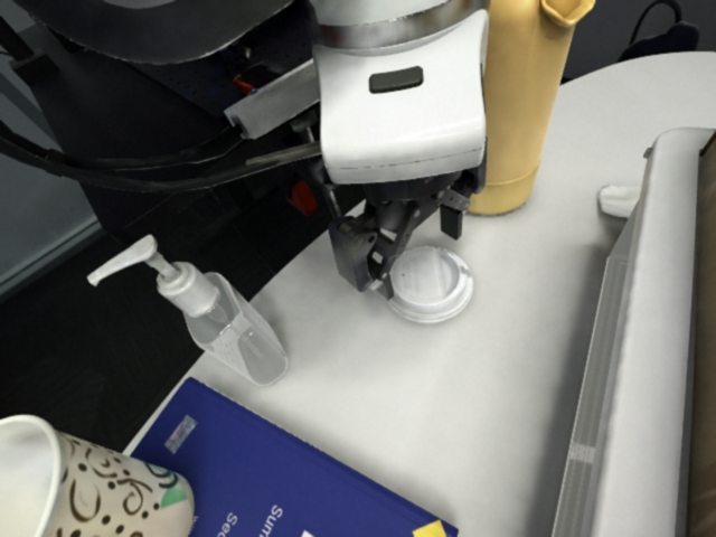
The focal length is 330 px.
Q: Estimate how far from the lens the hand sanitizer pump bottle near 223,338 is. I need it in centimeters. Digits only.
A: 23.7
Q: Please report the distance between the lens and the storage box near 659,431. I need it in centimeters. Digits only.
A: 13.8
Q: please estimate depth for the surface at 696,427
I need it in centimeters. Digits only.
A: 13.6
Q: What's the distance to the surface at 406,7 from the camera position? I need it in centimeters. Digits only.
A: 12.4
Q: Is the surface at 149,39 further away from the camera than the surface at 574,138? Write 1 for yes and 0 for no.
A: 0
Q: Give me the depth of the surface at 132,95. I need it in centimeters. Digits only.
A: 45.3
